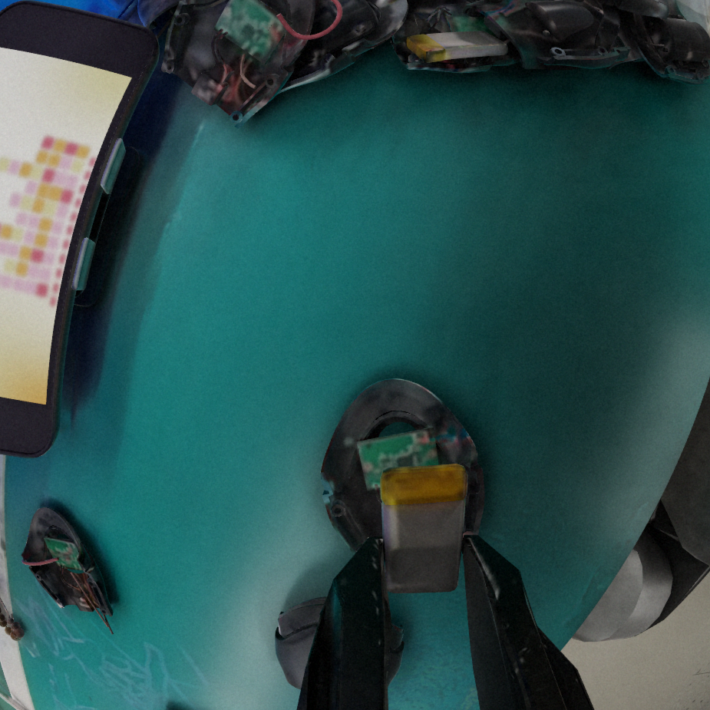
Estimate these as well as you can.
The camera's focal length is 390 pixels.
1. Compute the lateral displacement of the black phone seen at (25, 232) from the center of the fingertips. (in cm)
13.6 left
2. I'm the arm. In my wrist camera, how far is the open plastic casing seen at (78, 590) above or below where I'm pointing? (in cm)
8.8 down
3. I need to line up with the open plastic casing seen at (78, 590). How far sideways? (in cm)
16.5 left
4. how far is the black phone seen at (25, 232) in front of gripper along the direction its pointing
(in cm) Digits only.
3.7
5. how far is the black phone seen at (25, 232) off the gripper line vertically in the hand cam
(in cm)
8.1 up
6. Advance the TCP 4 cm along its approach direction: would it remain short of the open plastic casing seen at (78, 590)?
No
